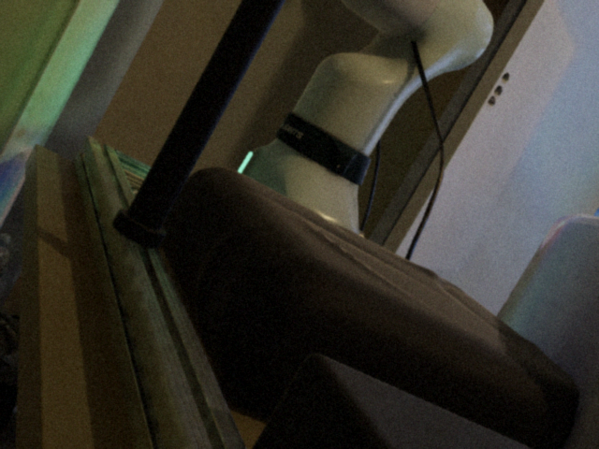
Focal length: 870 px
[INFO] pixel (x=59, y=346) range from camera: 1.7ft
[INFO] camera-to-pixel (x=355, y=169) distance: 3.4ft
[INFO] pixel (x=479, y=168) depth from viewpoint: 6.0ft
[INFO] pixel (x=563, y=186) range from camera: 6.9ft
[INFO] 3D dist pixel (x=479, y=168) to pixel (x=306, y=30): 2.8ft
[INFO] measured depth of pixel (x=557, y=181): 6.8ft
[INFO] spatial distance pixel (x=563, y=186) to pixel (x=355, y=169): 4.0ft
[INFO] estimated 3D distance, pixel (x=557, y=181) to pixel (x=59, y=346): 5.7ft
